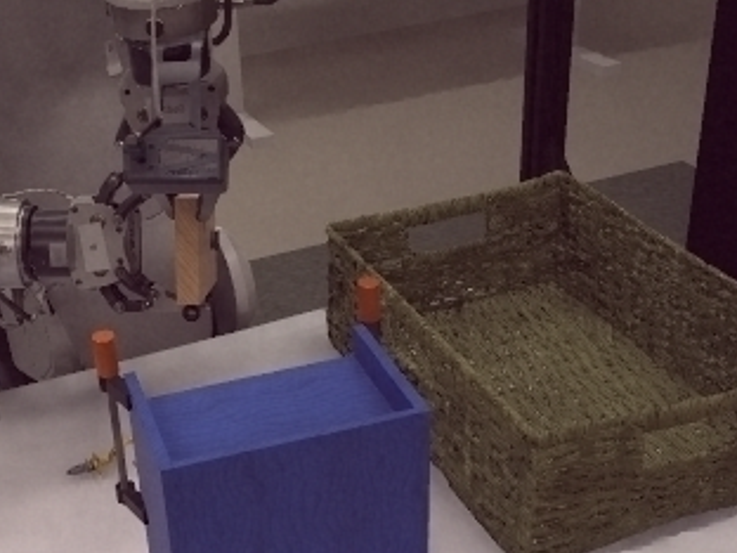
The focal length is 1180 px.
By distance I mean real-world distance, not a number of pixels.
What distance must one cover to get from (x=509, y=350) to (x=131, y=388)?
0.462 meters

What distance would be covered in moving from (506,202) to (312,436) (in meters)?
0.528

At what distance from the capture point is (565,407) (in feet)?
3.400

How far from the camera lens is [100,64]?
1.113 meters

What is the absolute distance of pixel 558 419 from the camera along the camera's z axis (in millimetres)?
1019

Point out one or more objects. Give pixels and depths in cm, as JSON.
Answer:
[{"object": "green woven basket", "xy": [497, 488], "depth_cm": 86.5}, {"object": "wooden board", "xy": [199, 235], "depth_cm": 90.8}]

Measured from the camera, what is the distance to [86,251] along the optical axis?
95.2 cm

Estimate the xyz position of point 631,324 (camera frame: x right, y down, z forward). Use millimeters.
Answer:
(242, 47, 1139)

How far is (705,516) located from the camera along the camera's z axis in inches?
36.19

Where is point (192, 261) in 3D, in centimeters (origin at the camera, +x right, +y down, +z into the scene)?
(-13.6, -1.2, 90.2)

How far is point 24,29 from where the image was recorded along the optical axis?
105.6 centimetres

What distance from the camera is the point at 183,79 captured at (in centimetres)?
77.7

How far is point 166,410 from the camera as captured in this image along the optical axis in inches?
30.34
